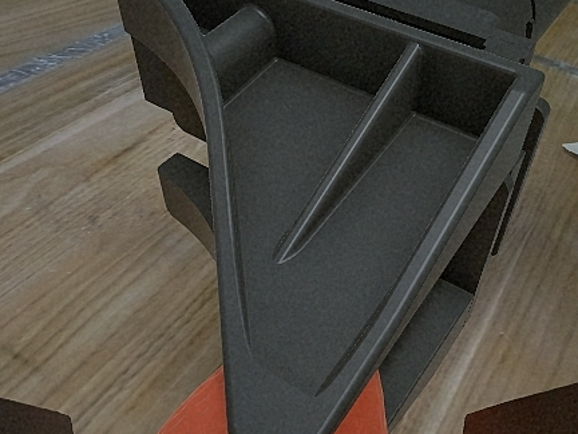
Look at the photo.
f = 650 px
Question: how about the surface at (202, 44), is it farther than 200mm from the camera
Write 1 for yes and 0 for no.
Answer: 0

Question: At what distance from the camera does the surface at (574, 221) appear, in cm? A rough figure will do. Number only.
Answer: 42

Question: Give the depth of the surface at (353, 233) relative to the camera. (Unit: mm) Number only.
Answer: 114

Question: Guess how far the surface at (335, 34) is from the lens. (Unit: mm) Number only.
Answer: 133

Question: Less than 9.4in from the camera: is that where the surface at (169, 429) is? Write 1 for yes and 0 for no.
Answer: 1

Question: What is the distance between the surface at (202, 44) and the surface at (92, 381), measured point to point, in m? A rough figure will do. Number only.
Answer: 0.19

